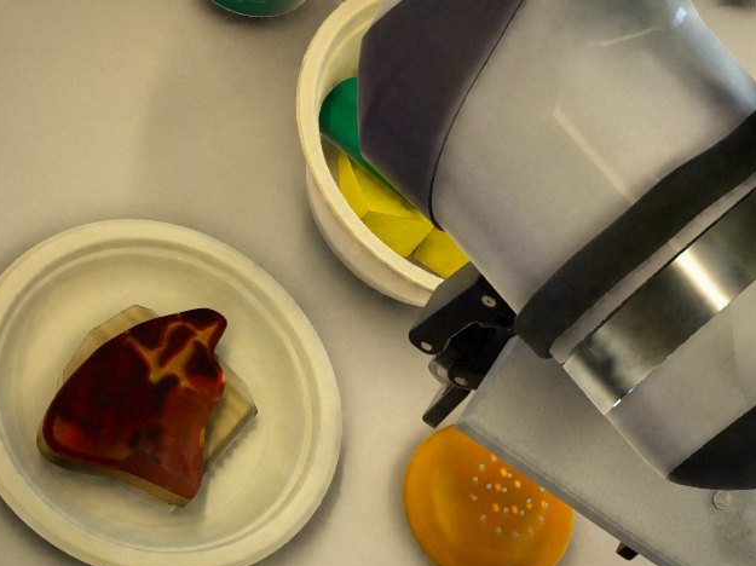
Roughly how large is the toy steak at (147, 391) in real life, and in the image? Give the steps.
Physical size ≈ 5.4 cm
Edges: (77, 368), (210, 413)
Size in pixels = √((210 - 77)² + (413 - 368)²) = 140 px
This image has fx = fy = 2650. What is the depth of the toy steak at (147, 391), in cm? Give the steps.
Distance = focal length · physical size / size in pixels = 2650 · 5.4 / 140 = 102.2 cm
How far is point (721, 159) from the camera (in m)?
0.72
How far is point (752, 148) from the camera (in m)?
0.72
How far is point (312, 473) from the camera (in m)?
1.04
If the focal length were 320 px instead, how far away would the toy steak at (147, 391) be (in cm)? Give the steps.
Distance = focal length · physical size / size in pixels = 320 · 5.4 / 140 = 12.3 cm
